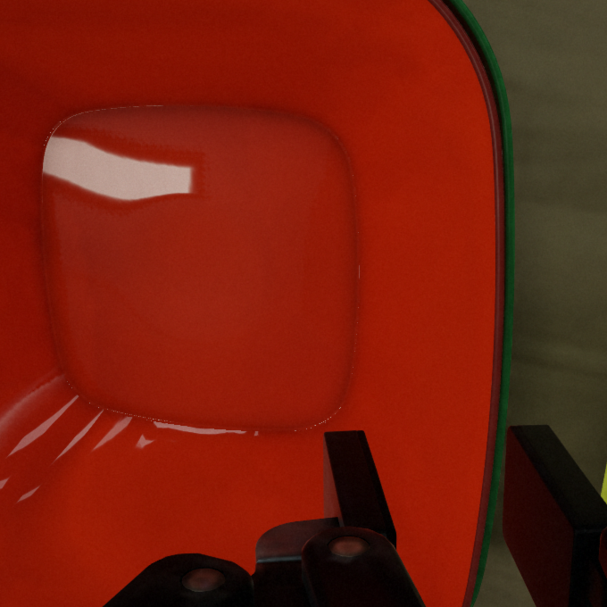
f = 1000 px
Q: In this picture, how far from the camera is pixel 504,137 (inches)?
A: Approx. 8.5 inches.
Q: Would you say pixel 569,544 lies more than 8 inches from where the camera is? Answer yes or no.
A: No.
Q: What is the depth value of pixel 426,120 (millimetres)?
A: Approx. 250 millimetres.
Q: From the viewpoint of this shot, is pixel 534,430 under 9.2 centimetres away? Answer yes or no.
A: No.
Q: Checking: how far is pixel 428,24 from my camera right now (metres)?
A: Approx. 0.218 metres.
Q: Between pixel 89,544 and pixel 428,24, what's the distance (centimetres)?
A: Approx. 19.0 centimetres.
